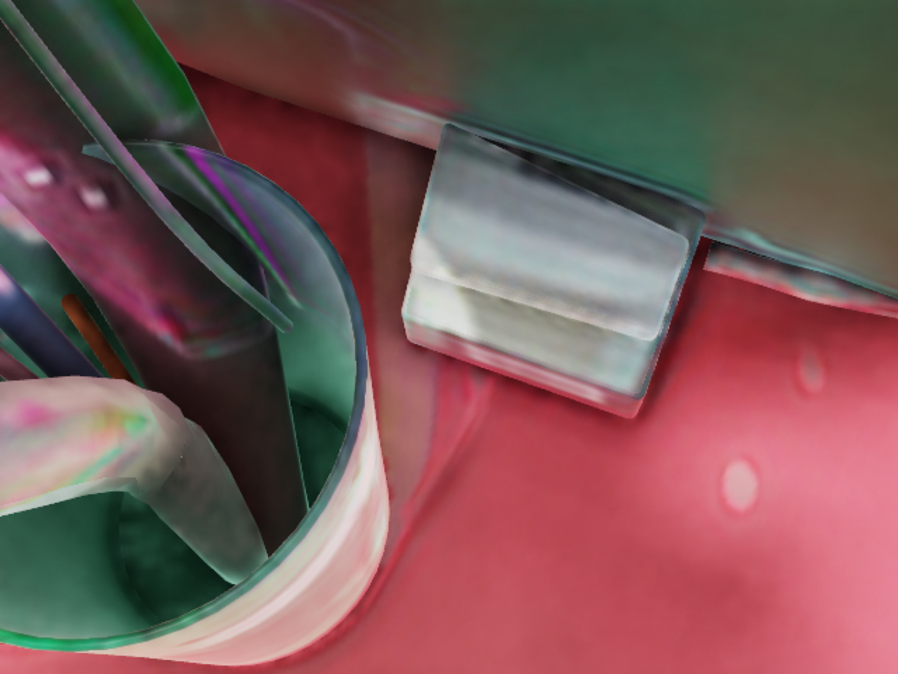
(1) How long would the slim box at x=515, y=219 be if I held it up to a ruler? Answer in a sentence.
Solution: It's about 5.1 centimeters long.
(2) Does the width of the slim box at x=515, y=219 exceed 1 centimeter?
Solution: Yes.
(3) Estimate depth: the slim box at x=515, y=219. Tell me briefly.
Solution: Close to 22.8 centimeters.
